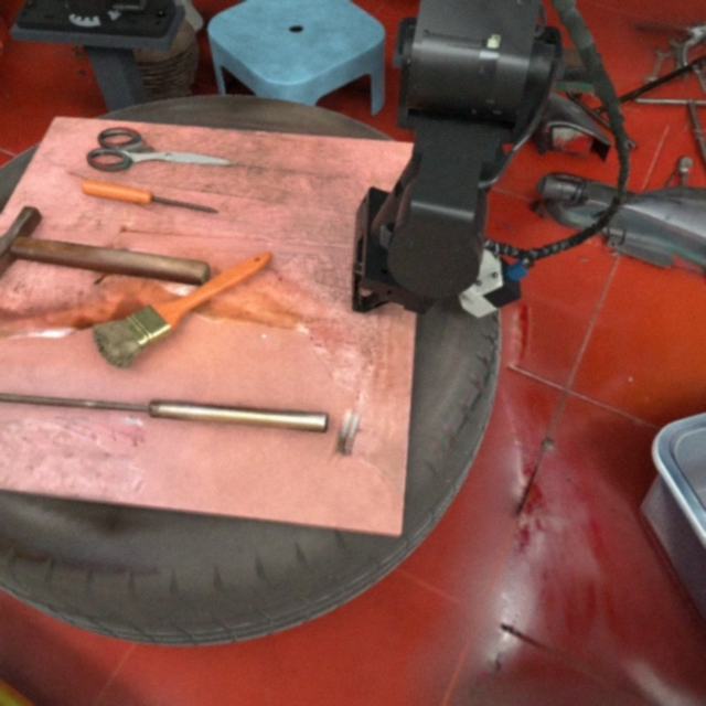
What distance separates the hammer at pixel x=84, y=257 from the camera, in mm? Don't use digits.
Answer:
five hundred ninety-nine millimetres
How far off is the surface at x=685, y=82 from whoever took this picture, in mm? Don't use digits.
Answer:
one thousand one hundred forty-six millimetres
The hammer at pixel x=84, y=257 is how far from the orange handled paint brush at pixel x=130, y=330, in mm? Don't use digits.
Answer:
one hundred four millimetres
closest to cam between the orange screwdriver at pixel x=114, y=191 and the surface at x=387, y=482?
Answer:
the surface at x=387, y=482
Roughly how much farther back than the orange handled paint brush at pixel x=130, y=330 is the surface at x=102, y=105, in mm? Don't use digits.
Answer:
five hundred forty-eight millimetres
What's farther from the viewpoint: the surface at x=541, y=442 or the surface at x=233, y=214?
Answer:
the surface at x=541, y=442
